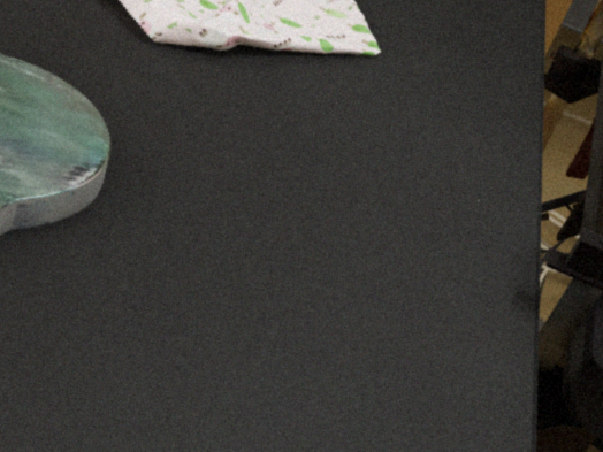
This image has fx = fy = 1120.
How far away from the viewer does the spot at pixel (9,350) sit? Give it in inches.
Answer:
19.9 inches from the camera.
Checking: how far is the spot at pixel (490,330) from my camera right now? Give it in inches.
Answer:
25.3 inches, roughly.
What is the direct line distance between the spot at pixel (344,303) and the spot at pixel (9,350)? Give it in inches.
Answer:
About 7.6 inches.
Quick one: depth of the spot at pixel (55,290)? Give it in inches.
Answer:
I'd say 21.6 inches.
